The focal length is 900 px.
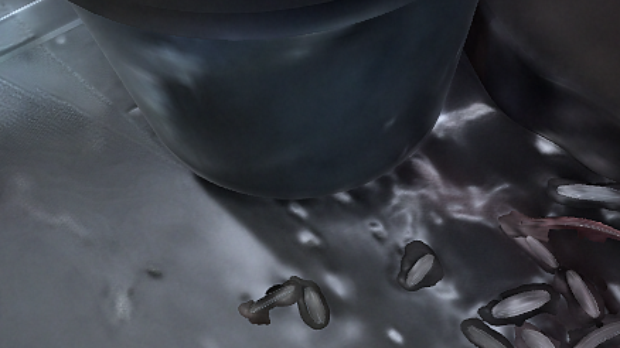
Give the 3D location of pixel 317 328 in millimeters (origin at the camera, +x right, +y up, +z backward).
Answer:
(5, -90, -524)

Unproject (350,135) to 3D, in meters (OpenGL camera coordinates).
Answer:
(0.022, 0.021, -0.490)

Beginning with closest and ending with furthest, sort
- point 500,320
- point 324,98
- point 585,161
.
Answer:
1. point 324,98
2. point 500,320
3. point 585,161

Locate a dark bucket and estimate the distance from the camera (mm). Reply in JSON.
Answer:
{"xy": [265, 60], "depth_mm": 405}

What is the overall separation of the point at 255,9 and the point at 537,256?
0.856 feet

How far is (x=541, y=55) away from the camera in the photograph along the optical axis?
0.53 m

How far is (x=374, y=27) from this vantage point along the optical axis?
39.6cm

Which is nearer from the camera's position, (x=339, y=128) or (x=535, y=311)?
(x=339, y=128)

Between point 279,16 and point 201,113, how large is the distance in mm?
128

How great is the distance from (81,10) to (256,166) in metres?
0.14

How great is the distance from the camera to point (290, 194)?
556 mm

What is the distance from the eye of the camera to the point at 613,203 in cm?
54.4

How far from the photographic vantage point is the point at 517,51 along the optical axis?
1.751ft

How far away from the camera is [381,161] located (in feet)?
1.78

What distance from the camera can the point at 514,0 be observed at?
1.805 feet

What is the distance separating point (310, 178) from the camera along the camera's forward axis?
534 mm

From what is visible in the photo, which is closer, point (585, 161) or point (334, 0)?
point (334, 0)

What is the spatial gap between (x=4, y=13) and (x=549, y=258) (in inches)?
15.66
